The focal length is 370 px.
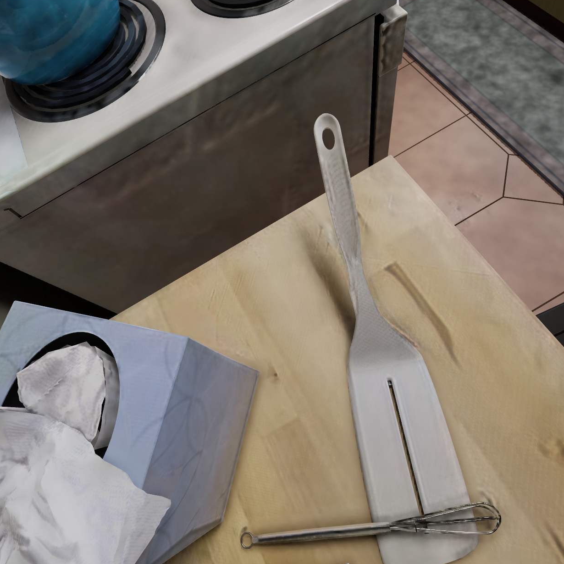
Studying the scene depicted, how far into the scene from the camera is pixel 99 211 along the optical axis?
1.673 ft

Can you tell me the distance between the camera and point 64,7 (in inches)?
16.04

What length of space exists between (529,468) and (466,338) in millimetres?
92

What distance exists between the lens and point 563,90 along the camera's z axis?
137.2 centimetres

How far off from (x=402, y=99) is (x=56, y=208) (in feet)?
4.793

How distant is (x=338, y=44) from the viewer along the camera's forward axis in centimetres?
47.4

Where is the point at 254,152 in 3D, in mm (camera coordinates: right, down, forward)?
(-41, -195, 561)

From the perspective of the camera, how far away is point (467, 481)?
0.251m

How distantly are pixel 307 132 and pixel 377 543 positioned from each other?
1.726 ft

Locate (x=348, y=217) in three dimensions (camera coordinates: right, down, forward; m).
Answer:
(0.050, -0.049, 0.281)

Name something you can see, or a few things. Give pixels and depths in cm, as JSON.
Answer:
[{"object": "spatula", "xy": [383, 461], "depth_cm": 26.2}, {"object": "metal utensil", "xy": [312, 532], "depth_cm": 25.0}]

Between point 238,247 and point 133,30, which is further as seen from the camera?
point 133,30

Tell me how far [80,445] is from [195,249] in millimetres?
542

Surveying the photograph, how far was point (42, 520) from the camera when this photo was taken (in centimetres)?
15.5

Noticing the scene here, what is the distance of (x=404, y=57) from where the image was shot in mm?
1595

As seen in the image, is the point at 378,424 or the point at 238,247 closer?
the point at 378,424

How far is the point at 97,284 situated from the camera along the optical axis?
63.8 cm

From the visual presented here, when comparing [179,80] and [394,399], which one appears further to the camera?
[179,80]
